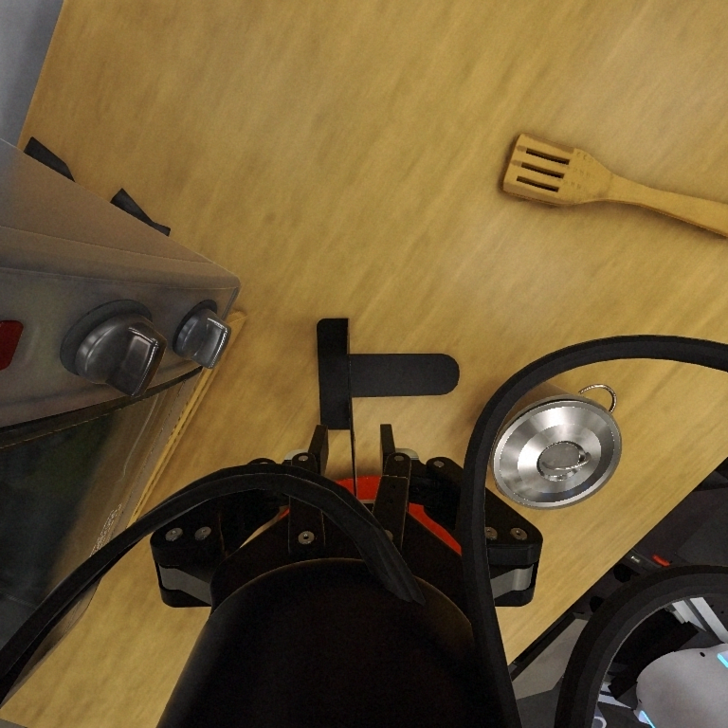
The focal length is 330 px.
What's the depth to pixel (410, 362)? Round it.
Looks like 34 centimetres.
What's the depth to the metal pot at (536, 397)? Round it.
Looks like 31 centimetres.
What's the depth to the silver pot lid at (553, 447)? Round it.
Looks like 30 centimetres.
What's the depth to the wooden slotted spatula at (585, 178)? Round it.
Looks like 29 centimetres.
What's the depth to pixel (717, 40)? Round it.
Looks like 27 centimetres.
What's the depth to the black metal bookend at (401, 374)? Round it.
Looks like 34 centimetres.
